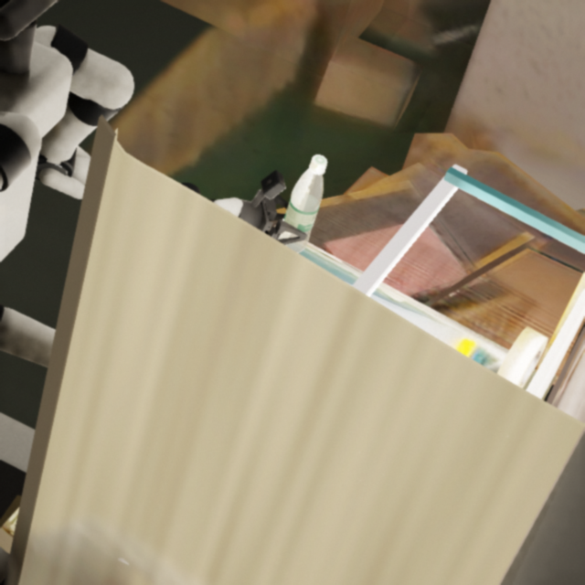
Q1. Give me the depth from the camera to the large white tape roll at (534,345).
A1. 9.7 feet

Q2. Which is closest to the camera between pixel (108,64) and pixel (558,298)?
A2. pixel (108,64)

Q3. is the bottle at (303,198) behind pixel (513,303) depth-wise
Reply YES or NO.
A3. NO

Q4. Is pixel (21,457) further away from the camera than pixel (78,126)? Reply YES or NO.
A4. YES

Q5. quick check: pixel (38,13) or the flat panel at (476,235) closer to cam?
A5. pixel (38,13)

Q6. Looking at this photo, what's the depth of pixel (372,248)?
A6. 11.8 feet

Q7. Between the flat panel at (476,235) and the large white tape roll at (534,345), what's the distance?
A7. 2.7 feet

